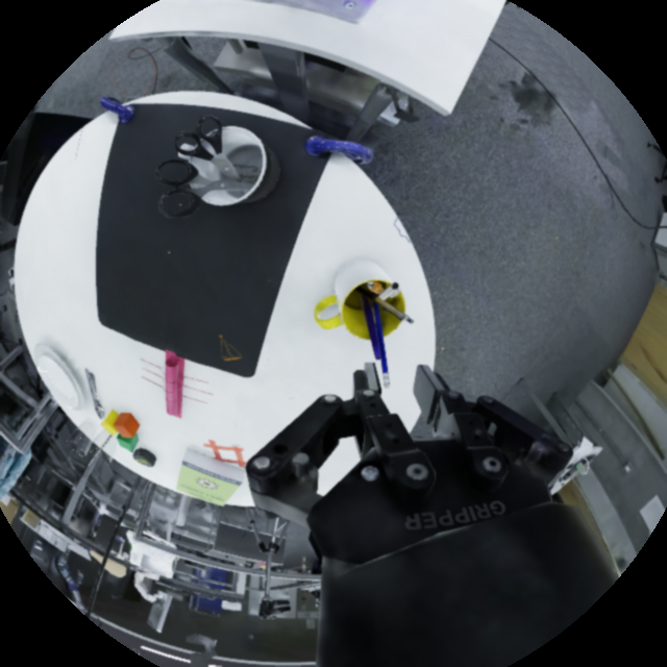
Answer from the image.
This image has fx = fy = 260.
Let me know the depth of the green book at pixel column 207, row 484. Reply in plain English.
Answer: Depth: 62.1 cm.
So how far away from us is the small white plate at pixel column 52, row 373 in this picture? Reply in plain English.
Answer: Its depth is about 43.6 cm.
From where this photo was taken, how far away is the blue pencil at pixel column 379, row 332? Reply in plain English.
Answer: 32.2 cm or so.
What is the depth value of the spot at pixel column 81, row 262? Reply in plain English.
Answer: Somewhere near 32.4 cm.
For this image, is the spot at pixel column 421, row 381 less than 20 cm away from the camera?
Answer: yes
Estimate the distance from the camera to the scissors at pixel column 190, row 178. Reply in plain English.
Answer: About 20.2 cm from the camera.
